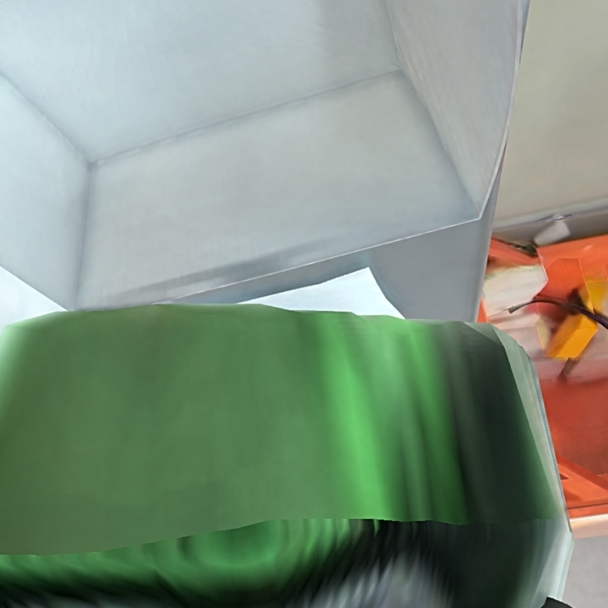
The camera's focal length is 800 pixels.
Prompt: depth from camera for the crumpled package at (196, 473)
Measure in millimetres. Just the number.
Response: 91

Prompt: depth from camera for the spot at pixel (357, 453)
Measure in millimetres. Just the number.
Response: 101

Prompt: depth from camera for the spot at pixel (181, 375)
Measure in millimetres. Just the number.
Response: 97

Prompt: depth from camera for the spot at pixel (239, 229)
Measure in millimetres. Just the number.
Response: 232

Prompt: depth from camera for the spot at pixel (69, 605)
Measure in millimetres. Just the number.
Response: 93

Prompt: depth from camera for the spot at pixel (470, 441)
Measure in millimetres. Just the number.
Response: 113

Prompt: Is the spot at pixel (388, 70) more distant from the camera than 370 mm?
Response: Nope.

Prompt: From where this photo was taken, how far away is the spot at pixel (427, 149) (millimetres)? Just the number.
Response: 220

